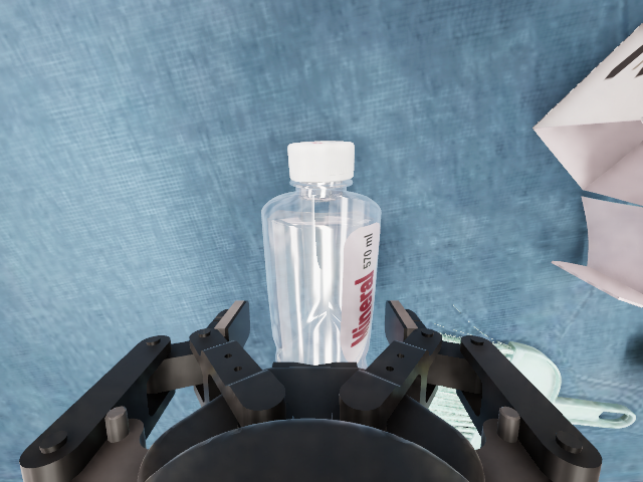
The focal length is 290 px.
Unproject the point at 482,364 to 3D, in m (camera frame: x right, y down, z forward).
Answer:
(0.057, 0.044, 0.102)

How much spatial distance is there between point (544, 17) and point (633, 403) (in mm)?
313

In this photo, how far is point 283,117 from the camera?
16.3 centimetres

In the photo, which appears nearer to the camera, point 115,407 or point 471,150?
point 115,407

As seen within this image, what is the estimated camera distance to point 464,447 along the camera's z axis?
7.0 centimetres

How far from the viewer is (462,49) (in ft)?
0.49

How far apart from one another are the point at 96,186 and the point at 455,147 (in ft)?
0.72

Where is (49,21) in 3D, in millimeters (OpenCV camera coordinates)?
(-139, -112, 147)

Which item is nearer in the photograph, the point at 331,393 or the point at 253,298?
the point at 331,393

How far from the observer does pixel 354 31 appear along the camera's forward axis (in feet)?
0.48

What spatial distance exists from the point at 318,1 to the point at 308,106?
0.05m

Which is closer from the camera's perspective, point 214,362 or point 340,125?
point 214,362

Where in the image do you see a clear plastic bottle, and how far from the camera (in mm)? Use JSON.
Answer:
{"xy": [342, 251], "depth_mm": 128}

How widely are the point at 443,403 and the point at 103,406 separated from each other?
0.24 metres

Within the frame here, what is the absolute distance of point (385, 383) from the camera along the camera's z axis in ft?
0.27

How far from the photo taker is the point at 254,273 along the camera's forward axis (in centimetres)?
20.1

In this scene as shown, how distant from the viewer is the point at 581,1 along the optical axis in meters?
0.14

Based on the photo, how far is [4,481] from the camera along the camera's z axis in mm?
291
